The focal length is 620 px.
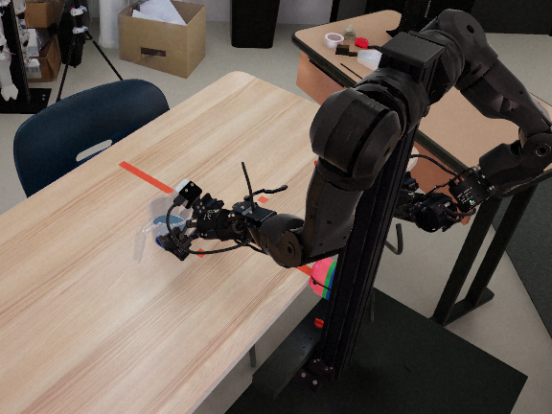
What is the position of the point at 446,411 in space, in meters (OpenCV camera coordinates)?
(0.355, 0.428, 1.313)

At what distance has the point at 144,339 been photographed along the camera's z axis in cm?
110.3

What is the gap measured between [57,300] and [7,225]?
0.784ft

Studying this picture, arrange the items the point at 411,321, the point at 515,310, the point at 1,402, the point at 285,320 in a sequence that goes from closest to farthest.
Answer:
the point at 1,402
the point at 411,321
the point at 285,320
the point at 515,310

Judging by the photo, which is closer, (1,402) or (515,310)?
(1,402)

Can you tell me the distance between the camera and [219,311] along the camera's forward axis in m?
1.17

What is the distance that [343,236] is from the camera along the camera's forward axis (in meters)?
0.92

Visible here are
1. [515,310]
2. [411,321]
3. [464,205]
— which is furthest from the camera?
[515,310]

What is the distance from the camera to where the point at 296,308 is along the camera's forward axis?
2102mm

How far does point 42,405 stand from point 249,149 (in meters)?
0.78

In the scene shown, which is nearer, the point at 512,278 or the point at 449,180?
the point at 449,180

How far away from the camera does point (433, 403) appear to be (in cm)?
132.4

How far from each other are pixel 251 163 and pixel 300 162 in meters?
0.12

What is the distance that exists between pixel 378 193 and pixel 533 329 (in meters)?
1.41

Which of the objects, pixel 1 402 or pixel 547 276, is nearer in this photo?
pixel 1 402

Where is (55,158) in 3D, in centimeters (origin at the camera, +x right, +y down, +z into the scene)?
(-53.2, -11.7, 148.2)

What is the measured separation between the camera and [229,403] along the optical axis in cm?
181.4

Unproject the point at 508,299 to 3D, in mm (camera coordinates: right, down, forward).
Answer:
(821, 327, 2227)

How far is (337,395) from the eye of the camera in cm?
131.6

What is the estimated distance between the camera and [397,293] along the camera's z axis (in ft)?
7.20

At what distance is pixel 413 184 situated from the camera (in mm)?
1271

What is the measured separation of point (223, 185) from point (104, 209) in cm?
27.3

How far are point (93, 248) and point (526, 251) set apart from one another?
5.772 feet
